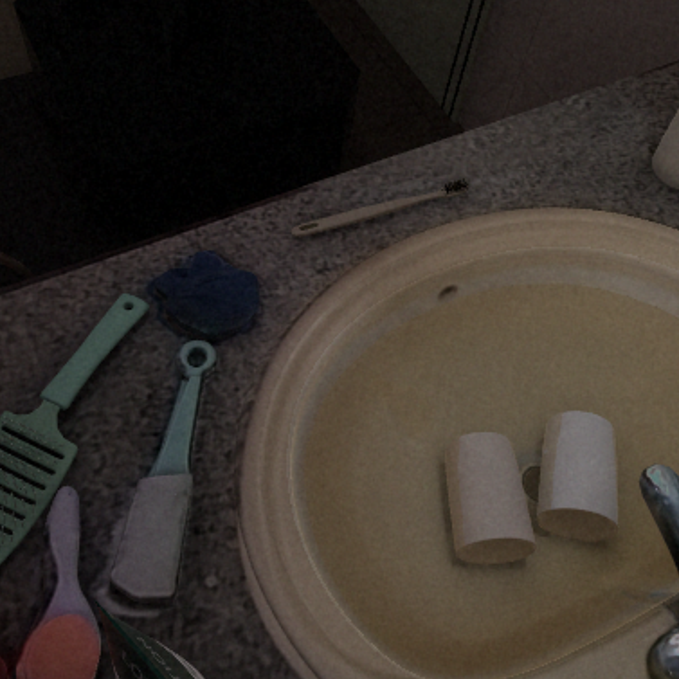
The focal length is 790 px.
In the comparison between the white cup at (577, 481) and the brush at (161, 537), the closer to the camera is the brush.
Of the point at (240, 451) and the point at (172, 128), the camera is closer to the point at (240, 451).
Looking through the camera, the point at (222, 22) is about 5.5 feet away.
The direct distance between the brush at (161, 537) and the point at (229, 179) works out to 3.9 feet.
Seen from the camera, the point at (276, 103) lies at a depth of 5.1 feet.
